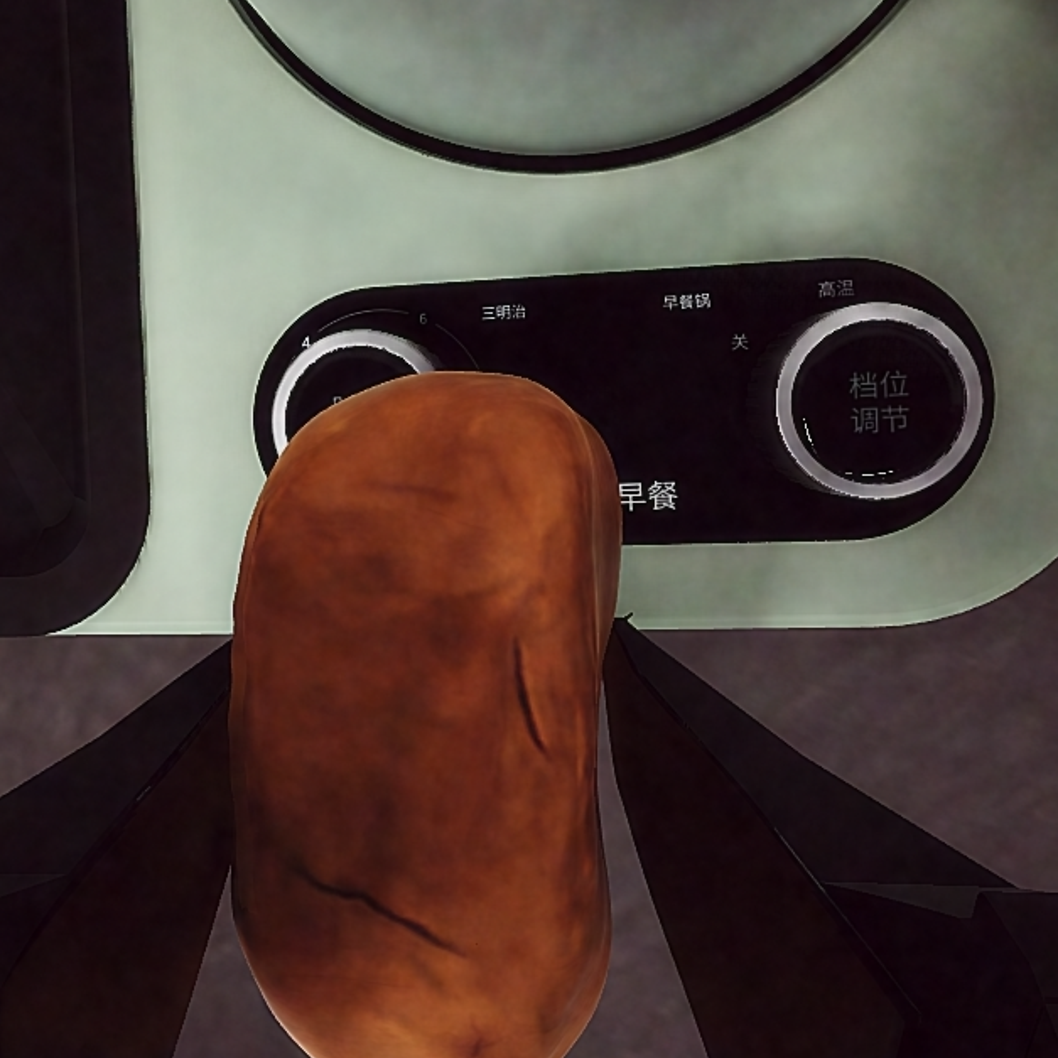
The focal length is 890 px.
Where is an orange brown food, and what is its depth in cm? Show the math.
Position in the image: (469, 508)
Edges: (228, 720), (598, 730)
Size in pixels = sqrt((598 - 228)^2 + (730 - 720)^2) = 370 px
Actual size ≈ 4.1 cm
Depth = focal length * actual size / size in pixels = 890 * 4.1 / 370 = 9.9 cm
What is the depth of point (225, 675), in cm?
11.0
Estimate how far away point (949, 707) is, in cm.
21.5
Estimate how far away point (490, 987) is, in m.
0.097
